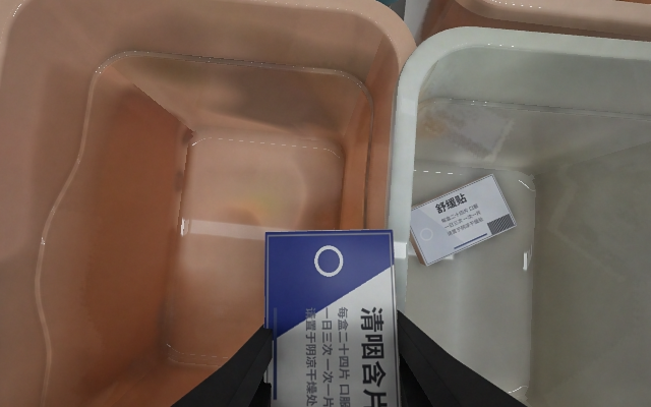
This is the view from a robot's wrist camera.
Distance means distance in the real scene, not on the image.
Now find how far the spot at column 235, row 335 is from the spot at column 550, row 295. The real-world distance between the spot at column 550, row 295 and the spot at column 235, row 335 is approximately 33.5 cm.
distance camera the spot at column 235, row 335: The camera's distance to the spot at column 235, row 335 comes out to 28.9 cm.
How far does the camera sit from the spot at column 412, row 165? The spot at column 412, row 165 is at a depth of 13.2 cm.
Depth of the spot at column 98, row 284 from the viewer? The estimated depth of the spot at column 98, row 284 from the camera is 20.2 cm.
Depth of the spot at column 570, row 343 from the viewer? The depth at the spot at column 570, row 343 is 24.8 cm.
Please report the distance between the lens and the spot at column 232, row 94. The depth at the spot at column 232, row 94 is 22.5 cm.
